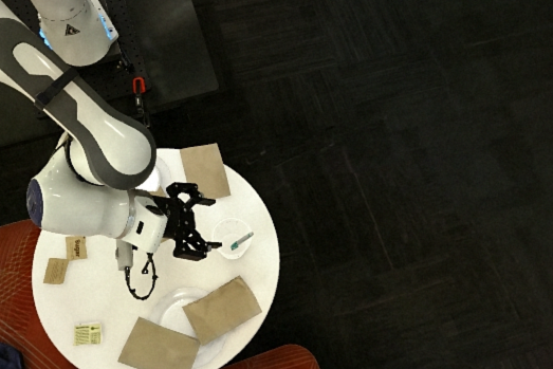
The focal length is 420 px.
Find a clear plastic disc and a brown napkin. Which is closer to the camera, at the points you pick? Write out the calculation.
Clear plastic disc: pixel (165, 316), depth: about 100.2 cm
Brown napkin: pixel (212, 173), depth: about 113.7 cm
Comparison: 100.2 < 113.7
Answer: clear plastic disc
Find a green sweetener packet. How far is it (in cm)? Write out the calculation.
Position in the image: (88, 334)
Opposite edges: (74, 334), (101, 332)
Size in pixels = sqrt((101 - 74)^2 + (334 - 332)^2) = 27 px
Physical size: about 6.2 cm
Depth = focal length * physical size / size in pixels = 420 * 6.2 / 27 = 96.4 cm
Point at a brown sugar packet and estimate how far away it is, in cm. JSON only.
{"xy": [73, 251], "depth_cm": 104.9}
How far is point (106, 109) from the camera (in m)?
0.564
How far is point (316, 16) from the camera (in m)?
2.208
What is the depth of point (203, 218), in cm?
109.9
